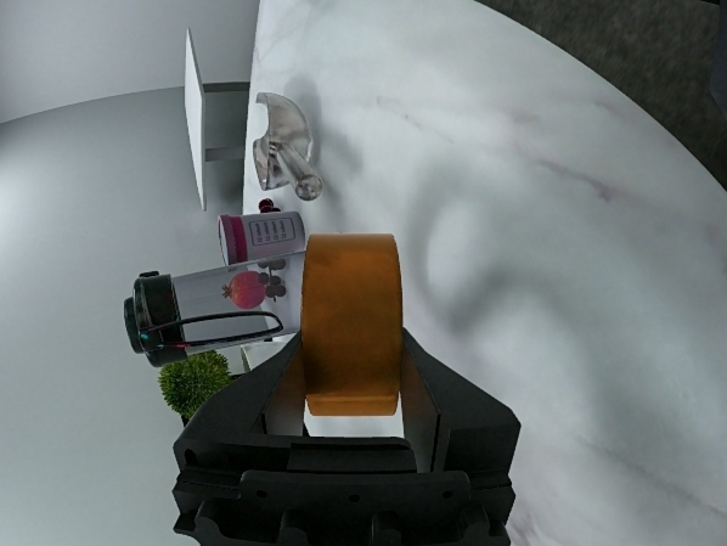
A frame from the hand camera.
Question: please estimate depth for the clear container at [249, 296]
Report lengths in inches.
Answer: about 11.6 in

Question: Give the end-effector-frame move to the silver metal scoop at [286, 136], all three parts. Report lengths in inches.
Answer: 2.6 in to the left, then 4.8 in up, then 7.8 in forward

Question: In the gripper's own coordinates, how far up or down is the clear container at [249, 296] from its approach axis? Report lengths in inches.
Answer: 0.6 in down

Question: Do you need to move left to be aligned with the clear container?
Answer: yes

